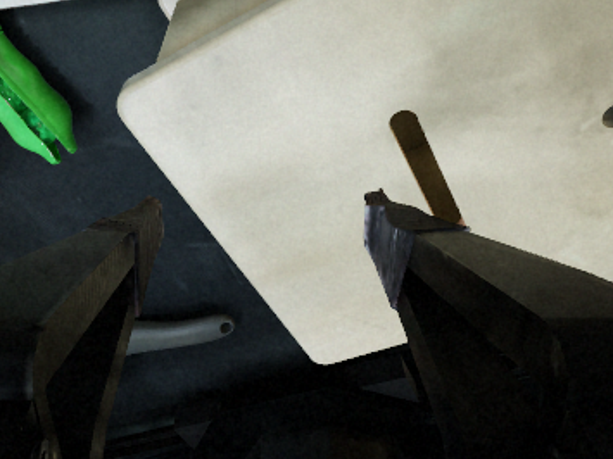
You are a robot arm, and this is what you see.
- more distant: the spot at pixel <410, 157> or the spot at pixel <270, 87>: The spot at pixel <410, 157>.
- distance between the spot at pixel <515, 147> and the spot at pixel <107, 26>: 18.6 centimeters.
- Distance (the spot at pixel <299, 180>, the spot at pixel <328, 68>): 4.0 centimeters.
- measured depth of the spot at pixel <299, 180>: 17.7 centimeters.
